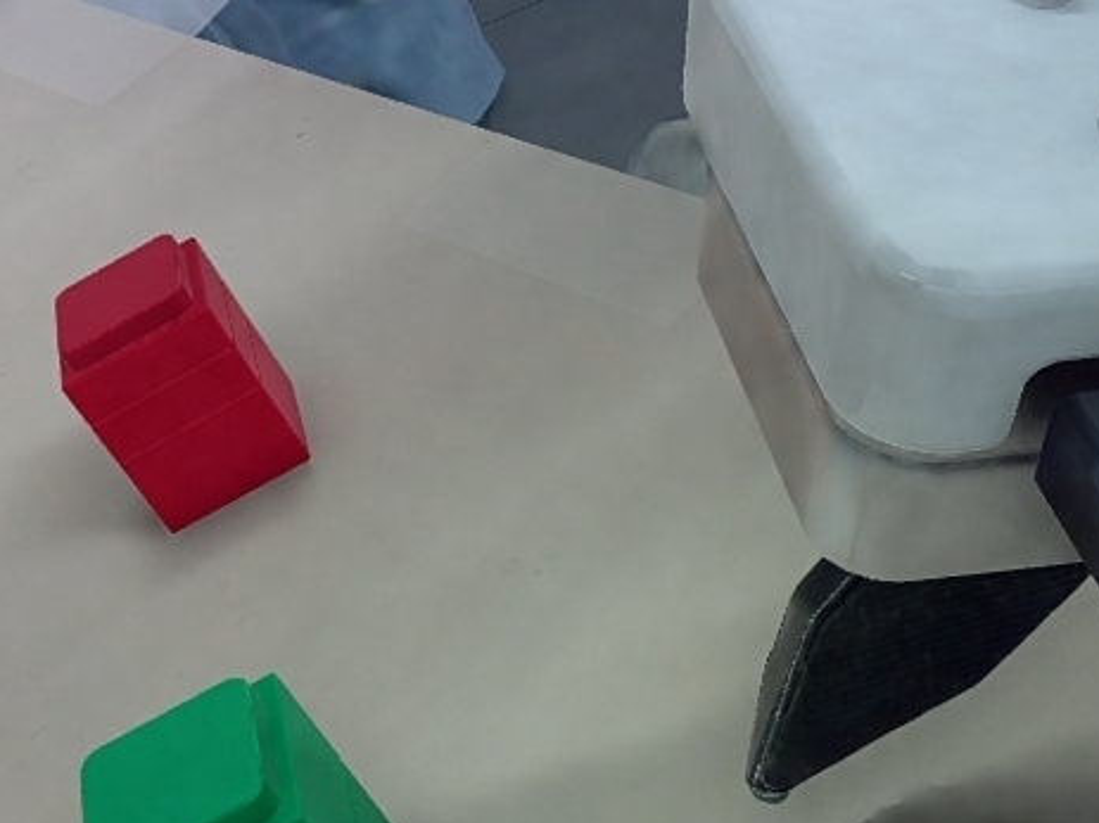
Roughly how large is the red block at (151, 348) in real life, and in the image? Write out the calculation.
True size ≈ 5.1 cm
Opposite edges: (99, 270), (248, 492)
Size in pixels = √((248 − 99)² + (492 − 270)²) = 267 px
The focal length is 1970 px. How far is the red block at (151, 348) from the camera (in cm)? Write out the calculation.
Depth = focal length × true size / size in pixels = 1970 × 5.1 / 267 = 37.6 cm
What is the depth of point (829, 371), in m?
0.12
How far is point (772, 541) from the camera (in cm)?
30.9
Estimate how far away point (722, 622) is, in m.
0.30
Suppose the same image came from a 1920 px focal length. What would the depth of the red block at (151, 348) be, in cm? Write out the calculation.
Depth = focal length × true size / size in pixels = 1920 × 5.1 / 267 = 36.7 cm
